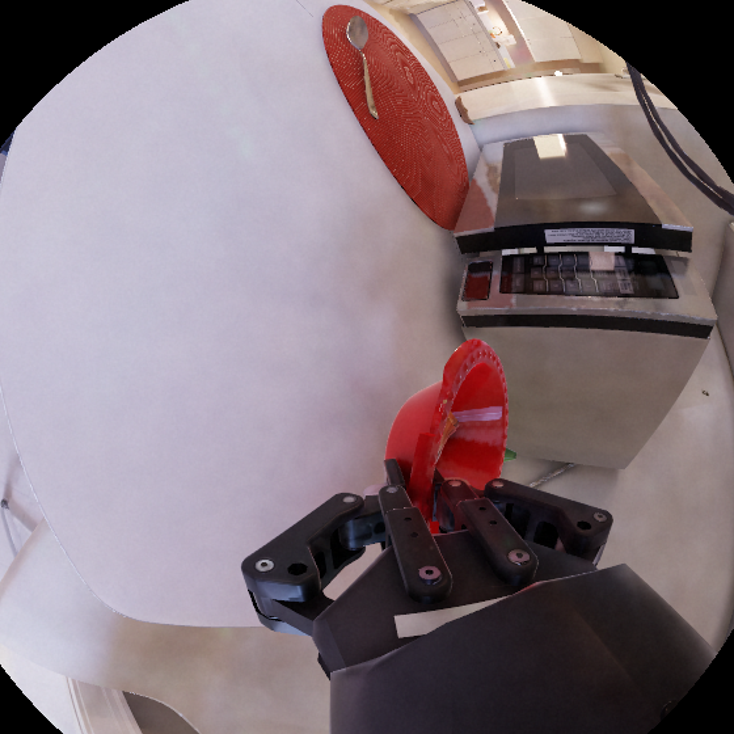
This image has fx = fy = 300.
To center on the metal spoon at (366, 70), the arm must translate left.
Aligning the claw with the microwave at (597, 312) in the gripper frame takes 7.3 inches to the right and 4.5 inches up.
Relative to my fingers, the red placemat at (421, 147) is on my right.
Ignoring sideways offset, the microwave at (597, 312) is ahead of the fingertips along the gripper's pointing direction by 1.9 inches.
